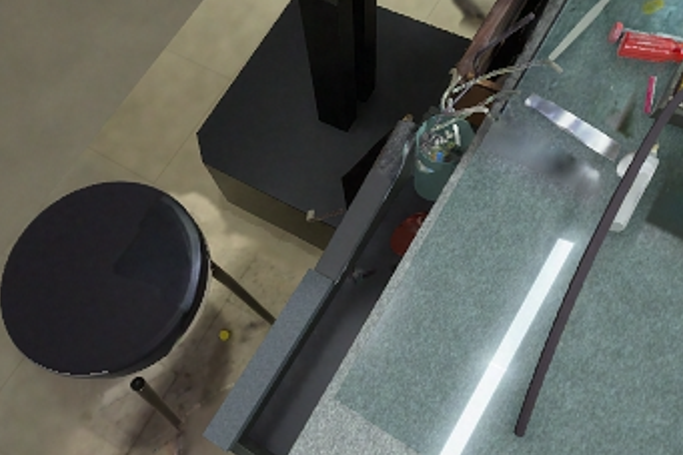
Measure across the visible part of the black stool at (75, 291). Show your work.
Actual size ≈ 37.5 cm
Edges: (2, 318), (208, 245)
Size in the image = √((208 − 2)² + (318 − 245)²) = 219 px
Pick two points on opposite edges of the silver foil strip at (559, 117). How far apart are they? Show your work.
Actual size ≈ 10.9 cm
Edges: (528, 98), (618, 154)
Size in the image = √((618 − 528)² + (154 − 98)²) = 106 px
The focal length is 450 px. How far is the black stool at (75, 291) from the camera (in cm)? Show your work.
Depth = focal length × actual size / size in the image = 450 × 37.5 / 219 = 77.1 cm
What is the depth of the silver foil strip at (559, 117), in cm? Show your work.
Depth = focal length × actual size / size in the image = 450 × 10.9 / 106 = 46.3 cm
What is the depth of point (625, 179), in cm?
36.6
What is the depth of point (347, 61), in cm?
90.8
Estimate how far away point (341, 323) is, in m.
0.613
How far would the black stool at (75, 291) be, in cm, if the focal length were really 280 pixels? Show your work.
Depth = focal length × actual size / size in the image = 280 × 37.5 / 219 = 47.9 cm
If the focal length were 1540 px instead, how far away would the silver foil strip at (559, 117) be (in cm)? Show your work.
Depth = focal length × actual size / size in the image = 1540 × 10.9 / 106 = 158.4 cm
